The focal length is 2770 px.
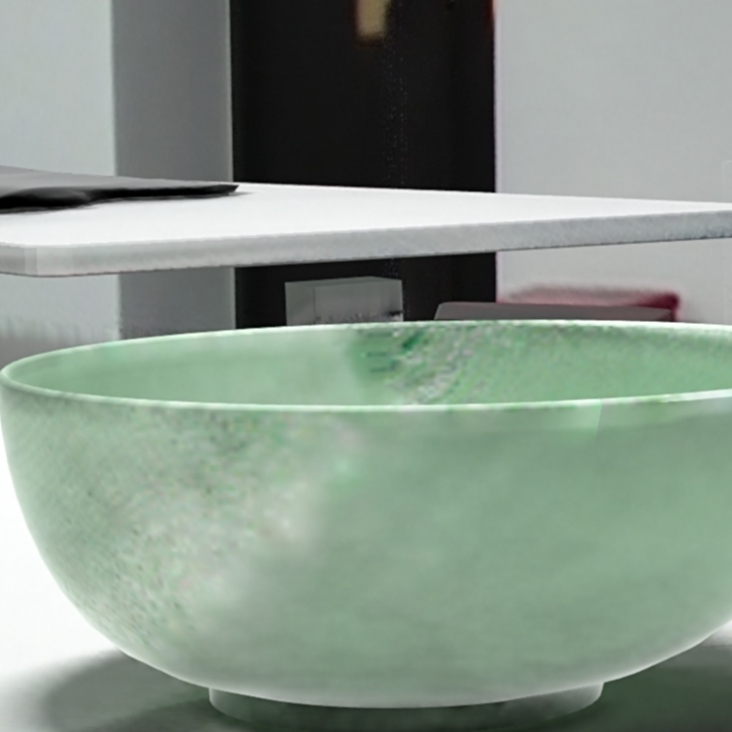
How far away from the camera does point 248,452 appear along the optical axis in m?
0.441

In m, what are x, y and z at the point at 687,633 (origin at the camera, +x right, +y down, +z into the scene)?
(0.055, 0.046, 0.474)

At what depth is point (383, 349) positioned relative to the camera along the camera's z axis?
58.1 centimetres

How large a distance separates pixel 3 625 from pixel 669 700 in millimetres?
160

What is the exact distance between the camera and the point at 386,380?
580 mm

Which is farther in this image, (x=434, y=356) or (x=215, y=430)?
(x=434, y=356)

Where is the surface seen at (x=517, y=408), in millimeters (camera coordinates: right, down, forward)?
(24, 7, 433)

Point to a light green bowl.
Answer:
(438, 581)

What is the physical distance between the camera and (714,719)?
49.2 cm

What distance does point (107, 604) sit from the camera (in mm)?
476

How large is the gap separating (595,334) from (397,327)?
0.042 metres

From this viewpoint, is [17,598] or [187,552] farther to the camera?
[17,598]

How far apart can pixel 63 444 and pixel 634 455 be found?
0.319ft

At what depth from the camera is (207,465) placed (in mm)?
445

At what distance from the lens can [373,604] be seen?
44.8cm

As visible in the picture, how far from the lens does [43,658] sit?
1.833 feet

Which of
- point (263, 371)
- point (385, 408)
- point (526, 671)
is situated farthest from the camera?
point (263, 371)
